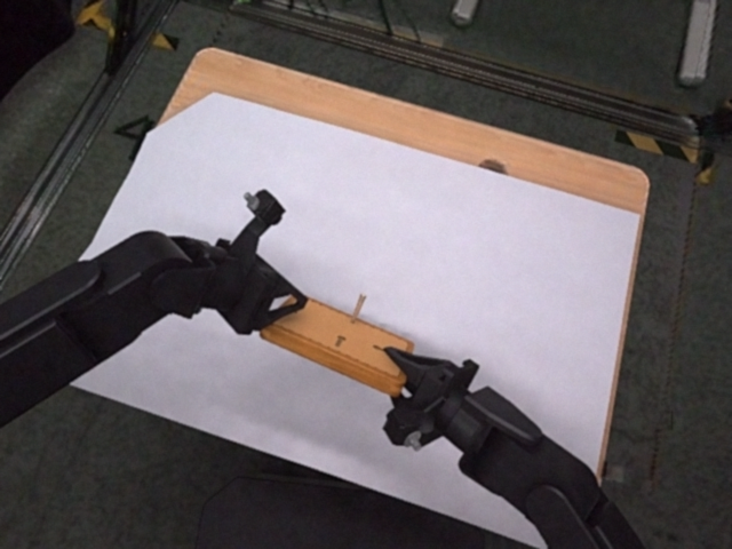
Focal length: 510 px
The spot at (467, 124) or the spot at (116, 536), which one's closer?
That's the spot at (467, 124).
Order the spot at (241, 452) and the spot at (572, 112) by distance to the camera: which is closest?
Closer: the spot at (241, 452)
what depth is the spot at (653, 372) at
Estimated at 146 cm.
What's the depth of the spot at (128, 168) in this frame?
About 163 cm.
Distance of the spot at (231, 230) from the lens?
Approximately 78 cm.
